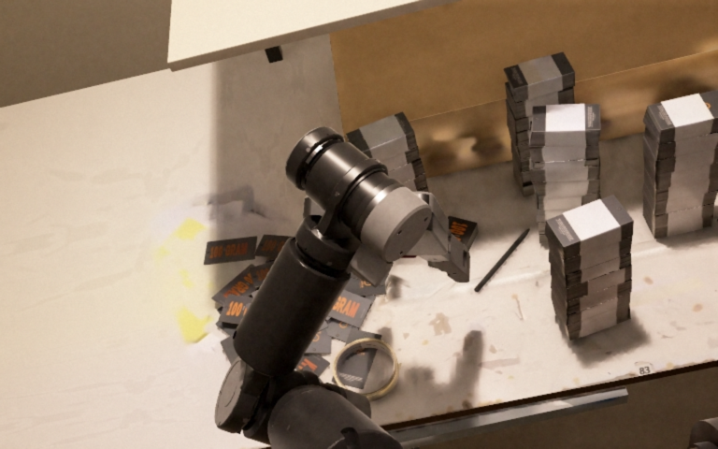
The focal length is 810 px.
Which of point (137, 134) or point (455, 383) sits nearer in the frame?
point (455, 383)

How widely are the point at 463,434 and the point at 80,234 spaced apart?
2.601 feet

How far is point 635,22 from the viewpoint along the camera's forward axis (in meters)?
1.321

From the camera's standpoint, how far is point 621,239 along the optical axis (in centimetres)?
99.6

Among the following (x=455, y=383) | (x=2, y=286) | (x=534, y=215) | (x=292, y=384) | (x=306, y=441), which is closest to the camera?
(x=306, y=441)

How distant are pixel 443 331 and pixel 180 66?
533 millimetres

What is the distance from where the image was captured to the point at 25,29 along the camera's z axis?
2.152 m

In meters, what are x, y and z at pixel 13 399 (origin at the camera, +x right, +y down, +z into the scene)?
(-0.544, 0.276, 1.272)

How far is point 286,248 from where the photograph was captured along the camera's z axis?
699 mm

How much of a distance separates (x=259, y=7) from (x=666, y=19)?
2.278ft

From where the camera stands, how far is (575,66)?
128.3cm

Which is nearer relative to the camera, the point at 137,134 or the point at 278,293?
the point at 278,293

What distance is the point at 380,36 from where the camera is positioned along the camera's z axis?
4.701ft

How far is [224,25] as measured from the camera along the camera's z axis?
1003 millimetres

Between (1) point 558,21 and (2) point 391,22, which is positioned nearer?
(1) point 558,21

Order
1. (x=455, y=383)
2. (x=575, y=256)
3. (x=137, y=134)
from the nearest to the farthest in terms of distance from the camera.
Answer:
(x=575, y=256) → (x=455, y=383) → (x=137, y=134)

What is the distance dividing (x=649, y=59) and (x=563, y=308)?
445 mm

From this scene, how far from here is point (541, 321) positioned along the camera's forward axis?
46.15 inches

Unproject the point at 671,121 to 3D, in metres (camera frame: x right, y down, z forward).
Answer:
(0.406, -0.134, 1.049)

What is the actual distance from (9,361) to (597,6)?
45.02 inches

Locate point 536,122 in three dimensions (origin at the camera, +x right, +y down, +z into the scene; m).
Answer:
(0.240, -0.138, 1.092)

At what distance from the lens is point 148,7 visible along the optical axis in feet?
7.025

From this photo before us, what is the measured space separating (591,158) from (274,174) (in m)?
0.601
